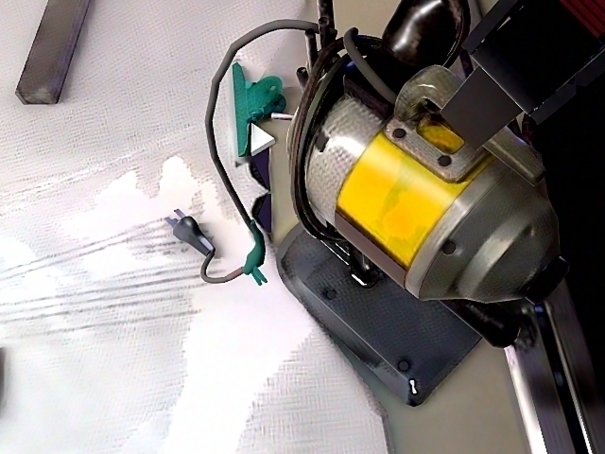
Q1. Would you say the grey cable at (251, 263) or the spot at (113, 24) is farther from the camera?
A1. spot at (113, 24)

Q2. Would you say the dark grey bar at (39, 90) or the grey power plug at (187, 234) is farther from the camera?
A2. dark grey bar

Q3. Would you say the spot at (339, 322) or the green clip at (250, 102) is farther from the camera?
A3. green clip at (250, 102)

Q4. Would you say the spot at (247, 393) or the spot at (222, 69) is farther from the camera?
A4. spot at (247, 393)

Q5. Would you say the spot at (326, 19) or the spot at (156, 199) is farther from the camera?
A5. spot at (156, 199)

Q6. What distance separates the spot at (307, 131) from the camera? Measure in inches. No need to be exact.
A6. 14

